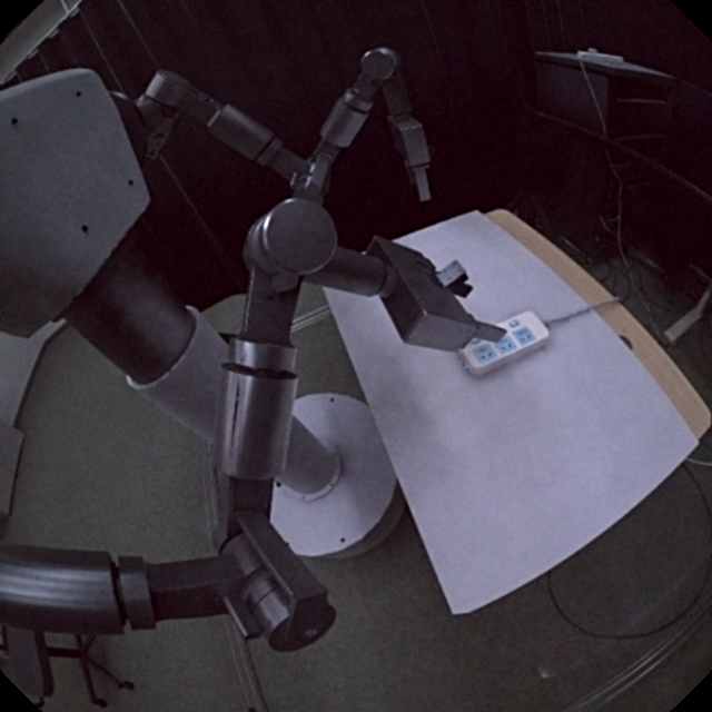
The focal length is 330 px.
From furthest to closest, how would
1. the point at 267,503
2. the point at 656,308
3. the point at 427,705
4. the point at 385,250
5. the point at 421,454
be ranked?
the point at 656,308
the point at 427,705
the point at 421,454
the point at 385,250
the point at 267,503

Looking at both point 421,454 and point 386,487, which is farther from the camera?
point 386,487

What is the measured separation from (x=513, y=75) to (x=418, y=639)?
216.2cm

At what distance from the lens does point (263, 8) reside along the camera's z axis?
2.400ft

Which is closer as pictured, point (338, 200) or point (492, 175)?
point (338, 200)

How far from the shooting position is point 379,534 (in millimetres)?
847

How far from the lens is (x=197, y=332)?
425 mm

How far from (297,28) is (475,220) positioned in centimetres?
114.4

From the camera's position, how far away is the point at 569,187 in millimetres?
1234

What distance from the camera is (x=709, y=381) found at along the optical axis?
2.714 ft

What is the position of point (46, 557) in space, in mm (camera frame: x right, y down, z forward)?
(-229, 149, 129)

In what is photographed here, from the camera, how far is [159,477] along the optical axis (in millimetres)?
1371

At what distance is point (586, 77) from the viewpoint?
27.72 inches

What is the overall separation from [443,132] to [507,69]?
56.3 centimetres

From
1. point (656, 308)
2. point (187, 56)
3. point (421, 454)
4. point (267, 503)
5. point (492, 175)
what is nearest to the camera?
point (267, 503)

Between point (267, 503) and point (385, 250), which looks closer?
point (267, 503)

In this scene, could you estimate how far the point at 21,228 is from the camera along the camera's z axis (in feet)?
0.500

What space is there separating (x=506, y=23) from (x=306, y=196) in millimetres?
1251

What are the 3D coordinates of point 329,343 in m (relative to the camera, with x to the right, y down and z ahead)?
(-0.125, -0.061, 1.562)

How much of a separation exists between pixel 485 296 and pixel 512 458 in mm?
344

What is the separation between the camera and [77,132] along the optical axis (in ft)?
0.638

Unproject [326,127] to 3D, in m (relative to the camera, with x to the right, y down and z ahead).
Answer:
(-0.062, -0.478, 0.566)

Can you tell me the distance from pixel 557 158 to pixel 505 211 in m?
0.873
